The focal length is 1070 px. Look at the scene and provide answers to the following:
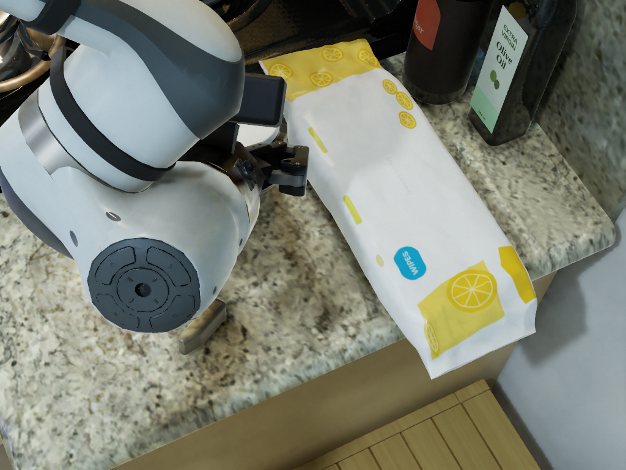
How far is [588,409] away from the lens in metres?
1.279

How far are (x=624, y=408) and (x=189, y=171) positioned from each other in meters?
0.674

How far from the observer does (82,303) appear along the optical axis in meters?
0.964

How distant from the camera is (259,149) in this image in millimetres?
902

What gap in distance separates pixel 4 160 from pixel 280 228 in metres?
0.382

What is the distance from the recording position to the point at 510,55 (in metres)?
0.992

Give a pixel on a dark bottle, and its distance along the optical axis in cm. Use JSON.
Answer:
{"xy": [536, 23], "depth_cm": 94.3}

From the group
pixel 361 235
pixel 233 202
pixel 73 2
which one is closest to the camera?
pixel 73 2

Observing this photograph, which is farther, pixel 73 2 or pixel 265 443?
pixel 265 443

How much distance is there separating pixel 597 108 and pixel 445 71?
155 millimetres

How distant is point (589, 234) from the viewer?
105.2 centimetres

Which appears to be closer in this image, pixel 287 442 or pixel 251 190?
pixel 251 190

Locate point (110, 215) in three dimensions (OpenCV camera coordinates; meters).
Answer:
(-0.124, -0.012, 0.657)

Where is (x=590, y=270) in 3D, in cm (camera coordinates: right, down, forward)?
(30.2, 3.8, 116.3)

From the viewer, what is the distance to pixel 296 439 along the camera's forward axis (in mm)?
1260

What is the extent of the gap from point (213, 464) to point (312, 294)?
30.5cm

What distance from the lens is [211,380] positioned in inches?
36.80

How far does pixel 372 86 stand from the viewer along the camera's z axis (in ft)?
3.450
